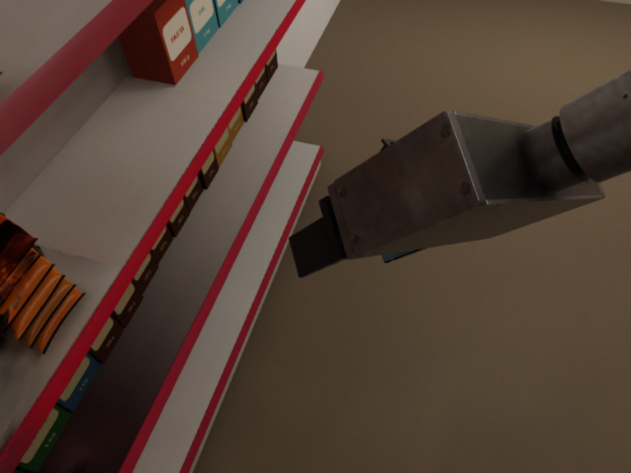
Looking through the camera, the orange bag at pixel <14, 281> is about 0.6 m away.
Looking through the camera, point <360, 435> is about 1.5 m away.
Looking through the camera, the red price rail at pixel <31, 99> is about 0.5 m away.
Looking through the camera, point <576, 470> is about 1.4 m away.
